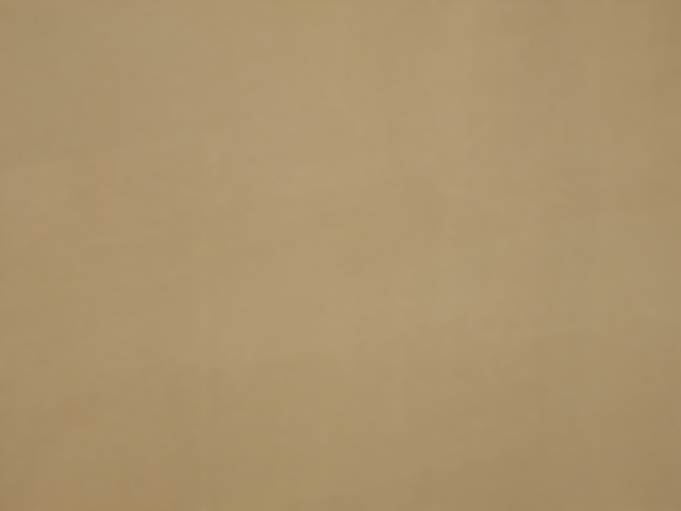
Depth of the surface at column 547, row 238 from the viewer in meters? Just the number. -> 0.381
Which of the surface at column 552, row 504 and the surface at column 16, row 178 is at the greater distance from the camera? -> surface at column 552, row 504
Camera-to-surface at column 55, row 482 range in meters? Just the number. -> 0.350
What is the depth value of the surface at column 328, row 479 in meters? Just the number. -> 0.375
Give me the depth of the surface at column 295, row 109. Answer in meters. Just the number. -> 0.351
